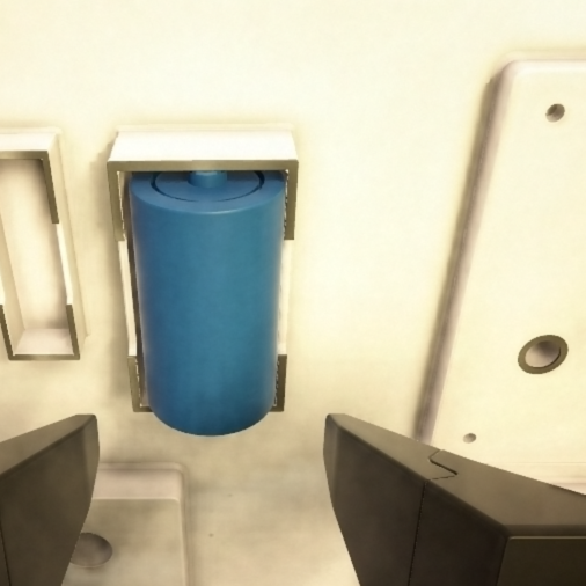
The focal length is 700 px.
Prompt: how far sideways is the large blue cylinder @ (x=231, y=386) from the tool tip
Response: Right by 0.4cm

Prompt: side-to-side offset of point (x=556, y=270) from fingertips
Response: Right by 8.2cm

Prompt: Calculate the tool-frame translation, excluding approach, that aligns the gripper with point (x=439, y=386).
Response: Right by 6.2cm and down by 1.2cm

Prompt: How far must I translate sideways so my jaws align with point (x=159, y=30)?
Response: Left by 1.1cm

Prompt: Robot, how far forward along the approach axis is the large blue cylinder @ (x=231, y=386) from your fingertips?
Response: ~1.5cm

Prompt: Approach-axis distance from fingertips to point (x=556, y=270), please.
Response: ~3.4cm

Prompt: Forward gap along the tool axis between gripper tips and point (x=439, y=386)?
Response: ~4.3cm

